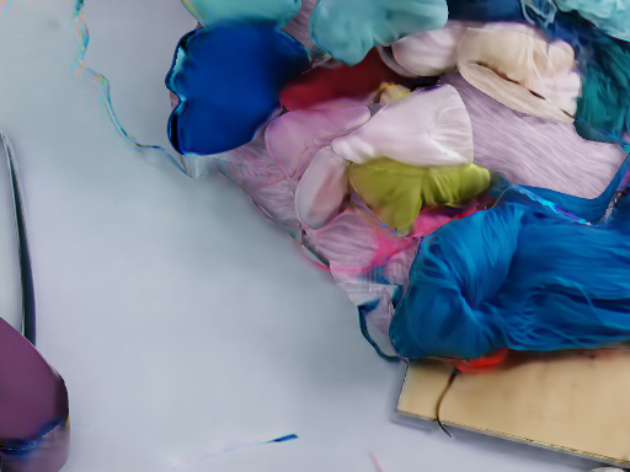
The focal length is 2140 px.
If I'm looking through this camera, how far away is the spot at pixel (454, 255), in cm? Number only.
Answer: 175
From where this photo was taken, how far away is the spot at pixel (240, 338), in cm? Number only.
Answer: 183
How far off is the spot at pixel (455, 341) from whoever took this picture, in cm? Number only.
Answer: 177
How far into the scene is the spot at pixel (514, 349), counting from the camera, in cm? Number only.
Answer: 178
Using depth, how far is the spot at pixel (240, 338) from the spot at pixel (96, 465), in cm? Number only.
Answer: 18
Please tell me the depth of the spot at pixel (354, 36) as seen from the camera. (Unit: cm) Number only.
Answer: 180
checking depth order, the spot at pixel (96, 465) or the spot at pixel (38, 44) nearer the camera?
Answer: spot at pixel (96, 465)
